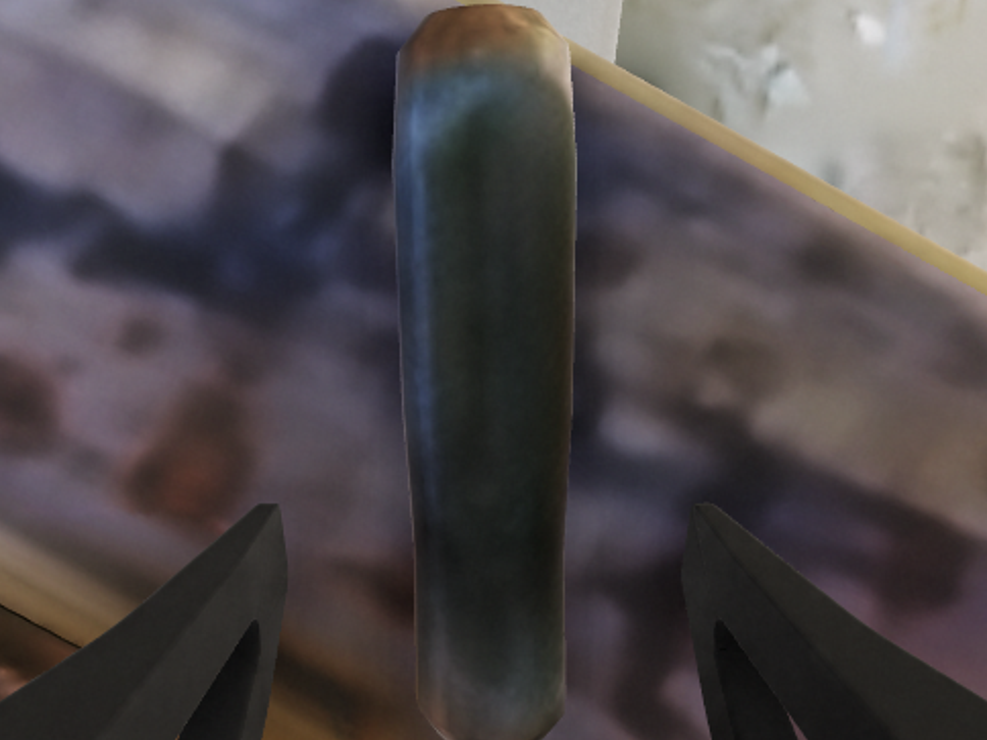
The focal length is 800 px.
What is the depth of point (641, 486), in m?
0.138
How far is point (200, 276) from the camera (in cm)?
13.7
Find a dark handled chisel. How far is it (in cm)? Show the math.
Pixel: (514, 300)
Opposite edges: (406, 457), (568, 457)
Apparent size = 568 - 406 = 162 px
True size ≈ 2.4 cm
Distance from the camera = focal length × true size / apparent size = 800 × 2.4 / 162 = 11.9 cm
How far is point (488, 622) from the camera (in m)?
0.116
